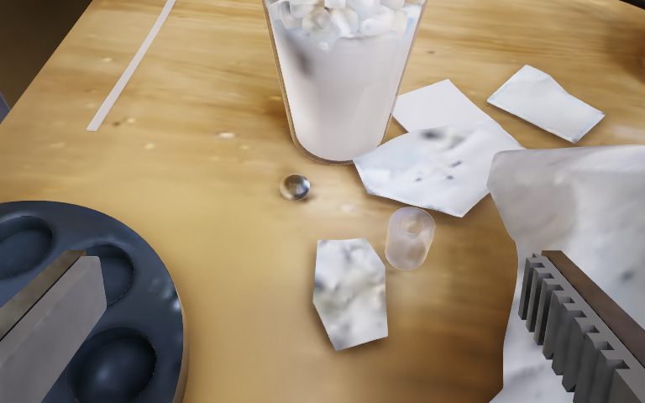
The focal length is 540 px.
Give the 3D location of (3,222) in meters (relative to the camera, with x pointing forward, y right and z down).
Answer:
(0.282, -0.167, 0.011)

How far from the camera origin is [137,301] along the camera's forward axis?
25.2 centimetres

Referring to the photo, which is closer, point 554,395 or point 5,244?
point 554,395

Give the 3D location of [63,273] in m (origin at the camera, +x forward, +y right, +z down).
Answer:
(0.093, -0.045, 0.012)

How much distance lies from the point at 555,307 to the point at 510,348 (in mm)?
123

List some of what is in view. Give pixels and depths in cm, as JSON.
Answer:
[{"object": "thin white strip", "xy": [98, 118], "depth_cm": 35.4}, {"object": "white paper", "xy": [437, 133], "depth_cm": 33.8}, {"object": "flat mottled shard", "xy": [356, 301], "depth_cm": 26.1}]

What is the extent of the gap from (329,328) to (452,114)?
0.173 meters

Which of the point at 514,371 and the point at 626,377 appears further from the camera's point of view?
the point at 514,371

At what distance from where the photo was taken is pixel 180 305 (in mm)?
251

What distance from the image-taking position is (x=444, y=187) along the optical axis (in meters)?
0.302

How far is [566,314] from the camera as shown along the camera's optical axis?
0.083 meters

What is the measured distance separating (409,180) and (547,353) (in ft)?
0.739

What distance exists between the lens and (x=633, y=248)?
167mm

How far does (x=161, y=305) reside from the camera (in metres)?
0.251

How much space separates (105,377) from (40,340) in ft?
0.592

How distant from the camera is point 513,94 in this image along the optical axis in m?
0.364

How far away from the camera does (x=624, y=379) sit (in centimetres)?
6.7

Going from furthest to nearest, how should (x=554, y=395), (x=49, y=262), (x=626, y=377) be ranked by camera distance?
(x=49, y=262) → (x=554, y=395) → (x=626, y=377)
